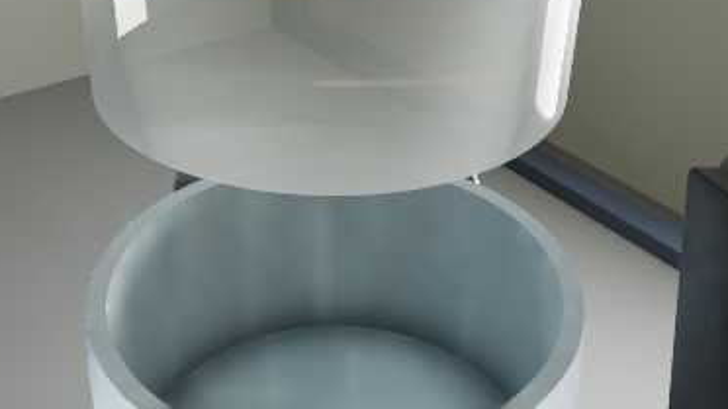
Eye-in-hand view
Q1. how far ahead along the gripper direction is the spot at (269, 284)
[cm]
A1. approx. 0.5 cm

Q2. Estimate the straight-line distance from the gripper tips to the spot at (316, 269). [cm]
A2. approx. 0.6 cm

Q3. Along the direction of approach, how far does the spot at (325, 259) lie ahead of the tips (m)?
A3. approx. 0.006 m

